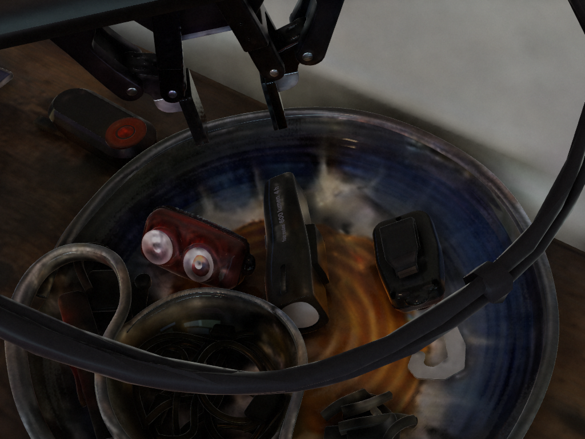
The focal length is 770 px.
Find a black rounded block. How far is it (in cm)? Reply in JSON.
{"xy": [118, 146], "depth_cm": 52.0}
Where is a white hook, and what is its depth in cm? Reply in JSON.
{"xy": [445, 373], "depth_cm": 39.7}
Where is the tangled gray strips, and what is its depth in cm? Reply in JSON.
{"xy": [376, 419], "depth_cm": 36.1}
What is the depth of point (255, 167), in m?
0.498
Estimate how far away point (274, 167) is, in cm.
49.8
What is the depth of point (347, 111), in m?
0.487
